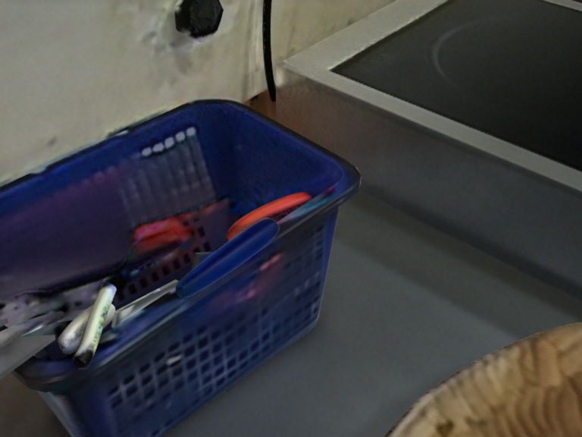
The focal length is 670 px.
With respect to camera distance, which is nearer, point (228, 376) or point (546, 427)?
point (546, 427)

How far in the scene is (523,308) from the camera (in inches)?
23.39

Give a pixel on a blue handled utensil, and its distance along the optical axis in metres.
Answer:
(207, 262), 0.409 metres

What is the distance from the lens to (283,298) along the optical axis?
0.511m

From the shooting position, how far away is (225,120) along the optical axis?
0.579 meters

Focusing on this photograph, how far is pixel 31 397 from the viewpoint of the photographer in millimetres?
511

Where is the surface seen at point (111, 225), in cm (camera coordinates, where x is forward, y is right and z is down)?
(53.0, -14.2, 0.6)

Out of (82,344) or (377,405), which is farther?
(377,405)

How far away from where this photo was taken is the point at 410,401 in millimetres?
516

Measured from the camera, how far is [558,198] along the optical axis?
0.514 meters

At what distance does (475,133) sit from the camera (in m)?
0.557

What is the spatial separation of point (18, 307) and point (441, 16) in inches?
20.61

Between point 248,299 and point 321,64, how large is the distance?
271mm

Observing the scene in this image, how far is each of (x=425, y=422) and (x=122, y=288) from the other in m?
0.292

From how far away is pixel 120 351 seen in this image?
37.9cm

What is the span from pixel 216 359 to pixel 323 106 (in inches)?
10.46

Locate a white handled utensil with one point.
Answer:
[76,337]

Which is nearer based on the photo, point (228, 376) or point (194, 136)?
point (228, 376)

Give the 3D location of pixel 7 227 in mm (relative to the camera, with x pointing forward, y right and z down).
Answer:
(475, -201, 7)
